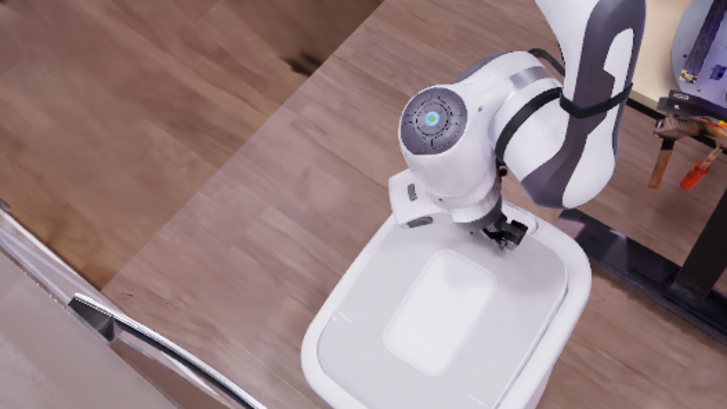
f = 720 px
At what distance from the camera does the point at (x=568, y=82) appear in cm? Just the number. 59.6
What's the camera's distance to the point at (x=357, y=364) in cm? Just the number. 97.7
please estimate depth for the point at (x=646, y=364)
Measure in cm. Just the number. 145.2
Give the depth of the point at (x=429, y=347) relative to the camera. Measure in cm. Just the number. 96.1
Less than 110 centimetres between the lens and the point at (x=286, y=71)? no
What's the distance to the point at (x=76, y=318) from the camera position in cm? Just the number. 70.3
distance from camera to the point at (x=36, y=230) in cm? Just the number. 191.4
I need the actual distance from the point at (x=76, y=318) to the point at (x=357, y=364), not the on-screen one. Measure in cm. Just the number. 39.5
